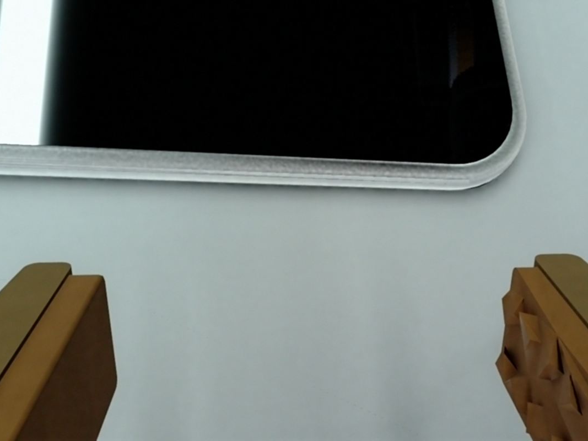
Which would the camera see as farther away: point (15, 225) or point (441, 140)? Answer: Point (441, 140)
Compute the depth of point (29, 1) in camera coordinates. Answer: 0.140m
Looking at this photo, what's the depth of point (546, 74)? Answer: 0.174m
